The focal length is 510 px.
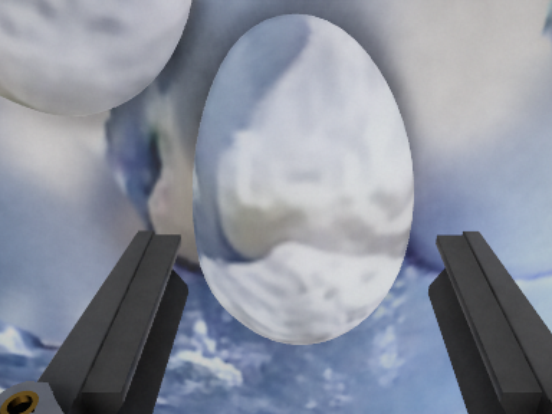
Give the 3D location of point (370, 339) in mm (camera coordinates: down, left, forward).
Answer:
(57, -41, 221)

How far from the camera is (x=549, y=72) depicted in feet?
0.525

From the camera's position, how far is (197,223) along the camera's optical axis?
0.178 metres

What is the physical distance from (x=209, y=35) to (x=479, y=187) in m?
0.106

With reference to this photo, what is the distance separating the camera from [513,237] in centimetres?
19.1

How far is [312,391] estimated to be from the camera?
0.239 m

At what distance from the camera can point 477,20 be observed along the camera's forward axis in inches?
6.04

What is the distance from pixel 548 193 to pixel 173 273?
134mm

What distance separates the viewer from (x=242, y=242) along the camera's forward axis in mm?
173

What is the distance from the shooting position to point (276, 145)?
15.5cm

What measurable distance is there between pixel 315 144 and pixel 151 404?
83mm

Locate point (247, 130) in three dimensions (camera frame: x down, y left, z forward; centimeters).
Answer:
(-2.3, 0.8, 15.4)

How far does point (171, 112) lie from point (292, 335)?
0.308ft

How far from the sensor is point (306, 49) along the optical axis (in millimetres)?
145

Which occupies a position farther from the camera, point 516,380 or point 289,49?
point 289,49

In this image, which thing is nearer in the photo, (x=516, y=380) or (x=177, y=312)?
(x=516, y=380)

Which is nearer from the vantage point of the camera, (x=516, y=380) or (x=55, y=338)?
(x=516, y=380)
